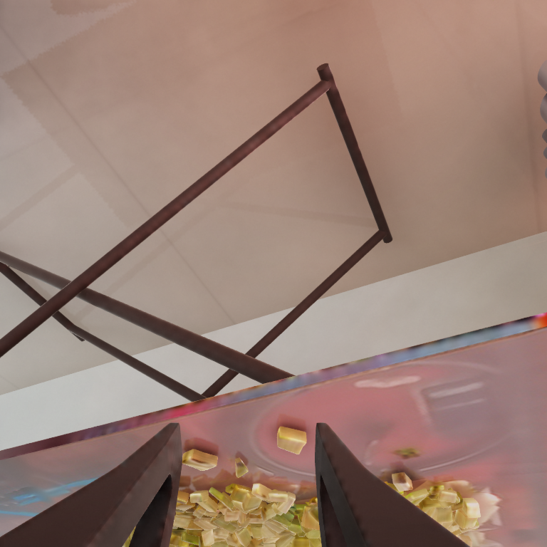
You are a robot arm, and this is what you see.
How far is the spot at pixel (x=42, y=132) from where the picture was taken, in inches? Approximately 37.9 in.
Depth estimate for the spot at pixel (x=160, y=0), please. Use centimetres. Approximately 79.8 cm.
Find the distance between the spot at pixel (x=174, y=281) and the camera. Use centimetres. Approximately 125.3 cm.
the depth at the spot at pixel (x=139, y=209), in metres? Approximately 1.092 m.
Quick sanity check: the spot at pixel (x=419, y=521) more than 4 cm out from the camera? Yes.
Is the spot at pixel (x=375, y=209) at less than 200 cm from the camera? Yes.
